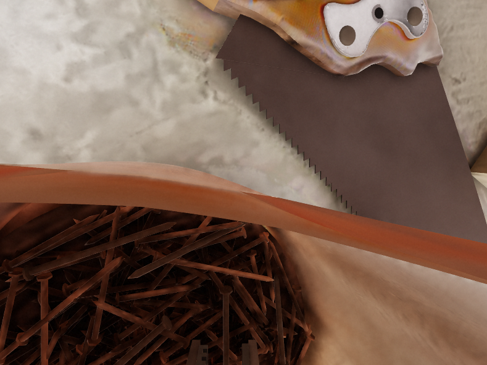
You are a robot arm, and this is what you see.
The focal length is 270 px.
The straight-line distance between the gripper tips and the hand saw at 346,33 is 6.9 in.
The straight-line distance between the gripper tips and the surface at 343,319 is 2.4 in.
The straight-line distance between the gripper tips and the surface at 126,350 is 1.9 in.
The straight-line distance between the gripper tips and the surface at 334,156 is 5.0 in.
